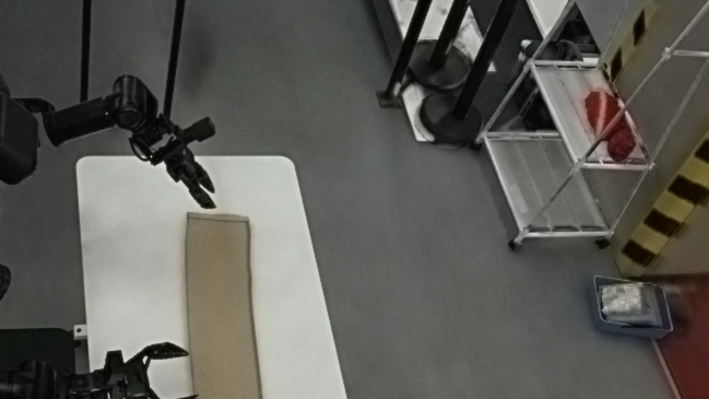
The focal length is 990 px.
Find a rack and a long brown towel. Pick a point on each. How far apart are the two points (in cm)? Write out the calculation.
Rack: at (540, 173), depth: about 400.5 cm
Long brown towel: at (225, 377), depth: about 231.4 cm
Offset in the image plane: about 133.9 cm
Depth offset = 400.5 - 231.4 = 169.1 cm
Distance = sqrt(offset in the image plane^2 + depth offset^2) = sqrt(133.9^2 + 169.1^2) = 215.7 cm
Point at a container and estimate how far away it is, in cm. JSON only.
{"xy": [653, 317], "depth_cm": 363.6}
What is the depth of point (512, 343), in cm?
357.4
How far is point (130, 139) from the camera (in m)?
2.326
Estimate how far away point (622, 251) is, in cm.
385.8
